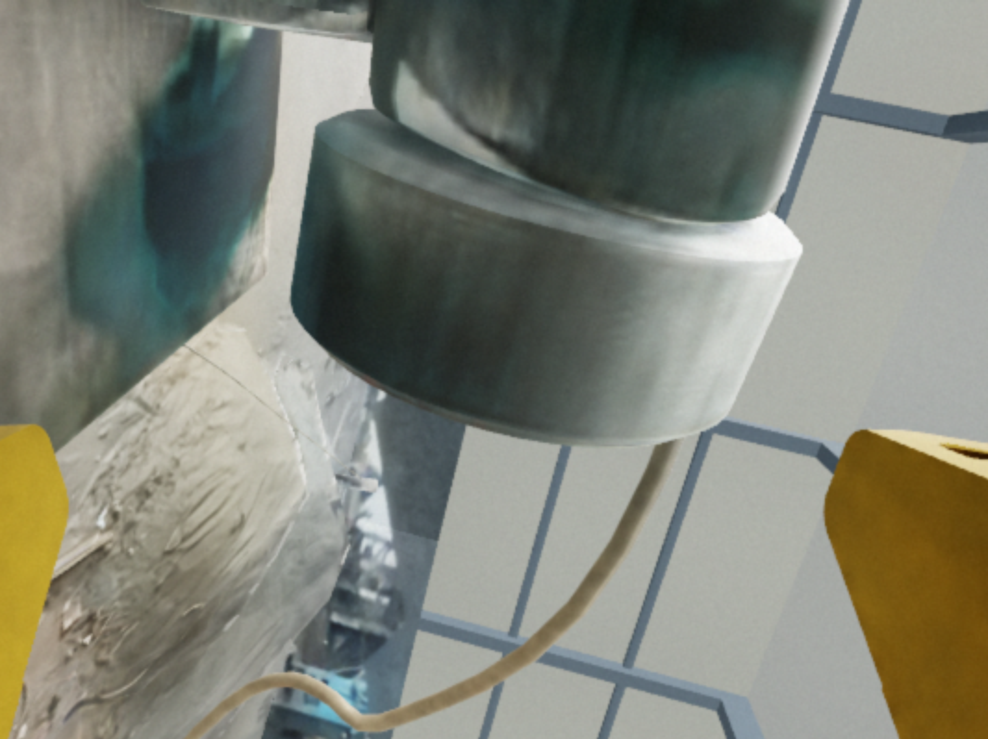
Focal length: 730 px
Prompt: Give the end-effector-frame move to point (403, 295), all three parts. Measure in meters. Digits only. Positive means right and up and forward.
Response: -0.005, 0.014, 0.024

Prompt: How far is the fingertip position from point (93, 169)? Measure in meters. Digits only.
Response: 0.079

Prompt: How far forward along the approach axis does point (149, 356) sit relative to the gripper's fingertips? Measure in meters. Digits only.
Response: 0.064

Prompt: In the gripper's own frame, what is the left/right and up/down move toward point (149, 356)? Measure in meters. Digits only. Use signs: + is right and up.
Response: -0.060, -0.018

